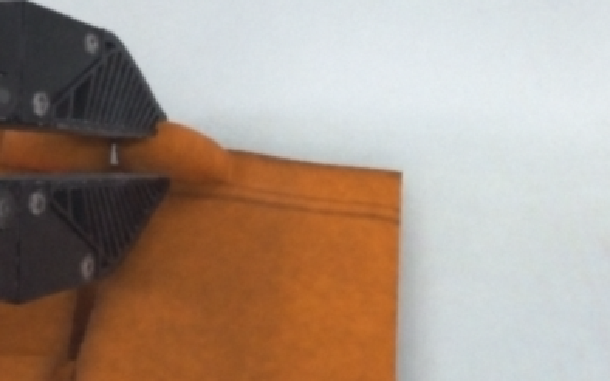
Of the pair the surface at [346, 205] and the surface at [259, 20], the one farther out is the surface at [259, 20].
The surface at [67, 344] and the surface at [336, 89] differ in depth, and the closer of them is the surface at [67, 344].
By my estimate, the surface at [291, 287] is 18.1 cm from the camera.
From the viewpoint of this photo, the surface at [23, 73] is 13.0 cm away.
From the lens, the surface at [516, 333] is about 18.7 cm away.
